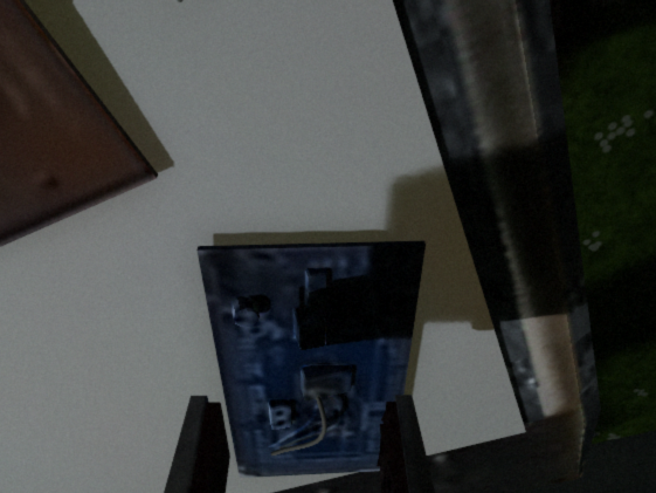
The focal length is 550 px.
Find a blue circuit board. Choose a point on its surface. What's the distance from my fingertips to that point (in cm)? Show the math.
Where the fingertips would meet: at (302, 428), depth ≈ 12.5 cm
Blue circuit board: at (335, 307), depth ≈ 14.3 cm
Ahead = object depth - fingertip depth = 14.3 - 12.5 = 1.8 cm
Right of the fingertips ≈ 0.8 cm
Down from the fingertips ≈ -2.7 cm
Distance = √(ahead² + right² + down²) = √(1.8² + 0.8² + (-2.7)²) = 3.3 cm
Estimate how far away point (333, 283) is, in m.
0.138
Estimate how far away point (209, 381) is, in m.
0.171
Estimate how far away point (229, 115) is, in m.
0.114
